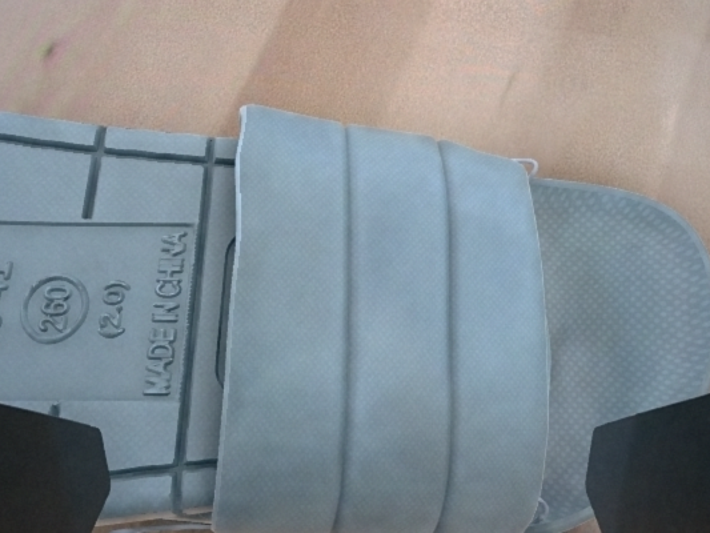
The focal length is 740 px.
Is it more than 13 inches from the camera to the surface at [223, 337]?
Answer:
nope
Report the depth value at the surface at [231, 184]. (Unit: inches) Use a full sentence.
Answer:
The surface at [231, 184] has a depth from the camera of 6.9 inches.
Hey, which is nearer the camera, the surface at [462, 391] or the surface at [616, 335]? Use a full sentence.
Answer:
Comparing the surface at [462, 391] and the surface at [616, 335], the smaller distance from the camera belongs to the surface at [462, 391].
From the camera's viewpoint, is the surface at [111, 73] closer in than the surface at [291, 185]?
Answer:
nope
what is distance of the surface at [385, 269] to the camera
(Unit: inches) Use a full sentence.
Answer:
In this image, the depth of the surface at [385, 269] is roughly 6.5 inches.
